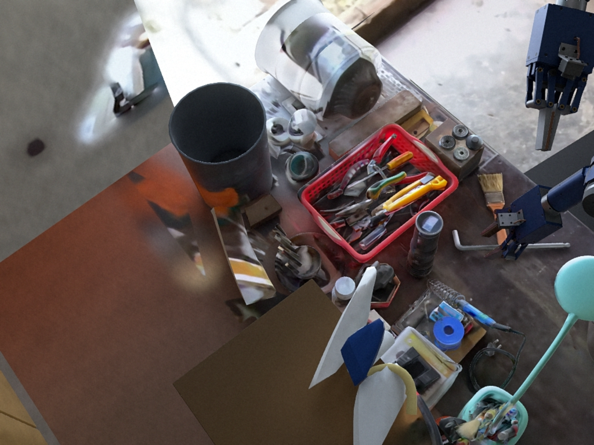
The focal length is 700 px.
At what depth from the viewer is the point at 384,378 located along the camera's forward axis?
104.7 cm

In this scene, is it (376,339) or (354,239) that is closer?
(376,339)

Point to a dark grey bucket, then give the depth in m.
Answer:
(234,175), 1.386 m

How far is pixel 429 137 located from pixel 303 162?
0.280 metres

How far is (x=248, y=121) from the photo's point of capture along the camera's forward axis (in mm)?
1500

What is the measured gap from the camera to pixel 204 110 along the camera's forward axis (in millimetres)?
1471

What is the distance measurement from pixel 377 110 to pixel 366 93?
9.9 cm

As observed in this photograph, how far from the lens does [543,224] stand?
4.170 ft

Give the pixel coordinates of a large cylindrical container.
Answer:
[295,55]

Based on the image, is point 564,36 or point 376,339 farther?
point 376,339

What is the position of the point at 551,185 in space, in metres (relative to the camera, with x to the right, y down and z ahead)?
(0.709, -0.104, 1.963)

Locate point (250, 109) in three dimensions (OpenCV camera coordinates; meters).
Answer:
(-0.096, -0.234, 1.454)

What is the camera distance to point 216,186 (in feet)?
4.664

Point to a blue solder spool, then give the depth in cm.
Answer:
(451, 328), 134.7 cm

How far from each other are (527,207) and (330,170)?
1.349 ft

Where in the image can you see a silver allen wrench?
(459, 246)

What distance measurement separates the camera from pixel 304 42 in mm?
1523

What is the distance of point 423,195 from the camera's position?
1477mm

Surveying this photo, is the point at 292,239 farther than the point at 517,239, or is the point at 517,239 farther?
the point at 292,239

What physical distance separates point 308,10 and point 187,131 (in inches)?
15.26

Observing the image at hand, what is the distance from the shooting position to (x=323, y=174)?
1.499 meters

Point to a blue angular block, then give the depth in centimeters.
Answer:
(368, 348), 104.7 centimeters
